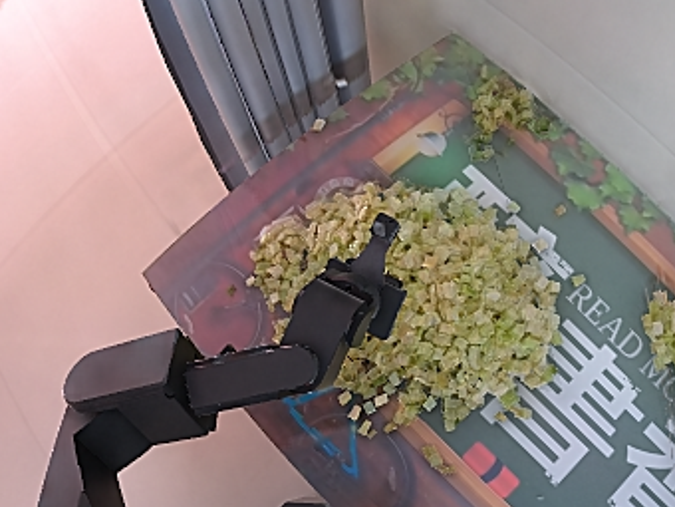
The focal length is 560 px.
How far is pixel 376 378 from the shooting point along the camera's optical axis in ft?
2.528

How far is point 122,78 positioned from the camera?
2076 millimetres

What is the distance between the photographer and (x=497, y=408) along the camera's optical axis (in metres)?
0.736

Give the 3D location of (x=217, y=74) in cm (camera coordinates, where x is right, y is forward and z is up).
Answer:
(-22.9, 97.0, 31.9)

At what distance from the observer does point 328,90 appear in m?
1.232

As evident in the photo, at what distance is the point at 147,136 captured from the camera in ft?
6.368

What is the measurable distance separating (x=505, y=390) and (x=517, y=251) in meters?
0.213

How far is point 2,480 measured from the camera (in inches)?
62.38

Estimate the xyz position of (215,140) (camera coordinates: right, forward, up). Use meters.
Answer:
(-0.291, 1.269, 0.260)

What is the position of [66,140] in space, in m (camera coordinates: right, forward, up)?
(-1.083, 2.012, 0.450)

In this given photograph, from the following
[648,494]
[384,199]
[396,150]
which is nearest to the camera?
[648,494]

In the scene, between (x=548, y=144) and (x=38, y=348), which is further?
(x=38, y=348)

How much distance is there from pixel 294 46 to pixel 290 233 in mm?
414

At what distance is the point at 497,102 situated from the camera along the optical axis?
35.47 inches

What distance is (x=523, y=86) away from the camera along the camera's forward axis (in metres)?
0.925

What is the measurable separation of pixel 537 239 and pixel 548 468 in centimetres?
34.8

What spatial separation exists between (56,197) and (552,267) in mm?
1800

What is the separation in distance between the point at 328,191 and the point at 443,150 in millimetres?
199

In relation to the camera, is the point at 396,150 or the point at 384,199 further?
the point at 396,150

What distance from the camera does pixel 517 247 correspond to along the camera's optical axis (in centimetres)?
80.9

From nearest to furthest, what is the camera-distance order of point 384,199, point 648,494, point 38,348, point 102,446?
1. point 102,446
2. point 648,494
3. point 384,199
4. point 38,348

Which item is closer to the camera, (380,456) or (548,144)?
(380,456)

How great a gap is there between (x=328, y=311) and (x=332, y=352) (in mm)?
41
